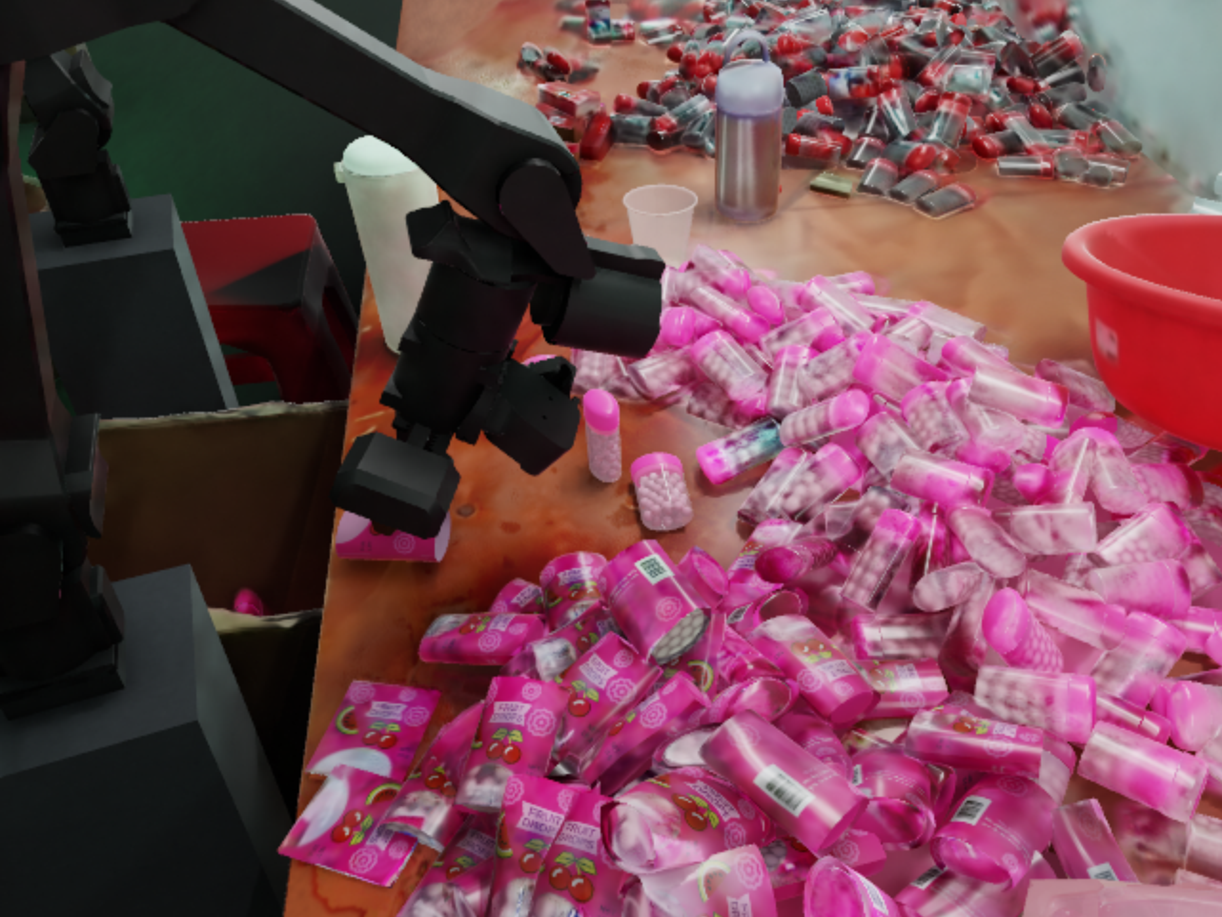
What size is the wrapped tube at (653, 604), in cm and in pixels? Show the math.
True size ≈ 6.8 cm
Edges: (614, 557), (689, 648)
Size in pixels = √((689 - 614)² + (648 - 557)²) = 118 px
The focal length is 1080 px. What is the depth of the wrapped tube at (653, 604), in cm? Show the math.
Depth = focal length × true size / size in pixels = 1080 × 6.8 / 118 = 62.2 cm
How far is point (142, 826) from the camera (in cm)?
65.0
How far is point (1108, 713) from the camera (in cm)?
60.5
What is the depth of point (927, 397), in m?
0.753
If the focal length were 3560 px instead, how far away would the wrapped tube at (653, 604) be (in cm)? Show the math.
Depth = focal length × true size / size in pixels = 3560 × 6.8 / 118 = 205.2 cm
